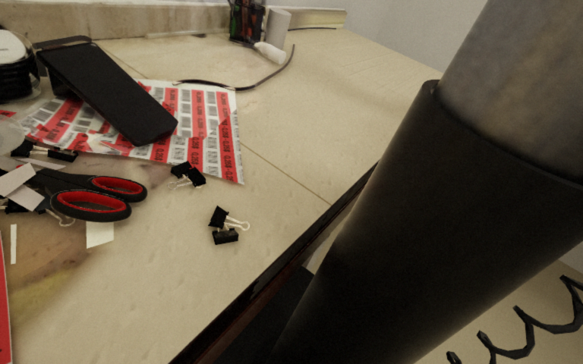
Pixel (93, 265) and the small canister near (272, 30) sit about 0.79 m from each other.
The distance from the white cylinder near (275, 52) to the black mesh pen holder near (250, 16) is 0.14 m.
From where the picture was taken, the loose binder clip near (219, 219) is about 0.34 m away.
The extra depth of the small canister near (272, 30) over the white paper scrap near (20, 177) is 0.57 m.
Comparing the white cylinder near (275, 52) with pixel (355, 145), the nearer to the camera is pixel (355, 145).
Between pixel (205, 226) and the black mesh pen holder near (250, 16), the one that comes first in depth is pixel (205, 226).
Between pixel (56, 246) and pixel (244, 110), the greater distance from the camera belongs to pixel (244, 110).
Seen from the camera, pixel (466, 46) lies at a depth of 0.20 m.
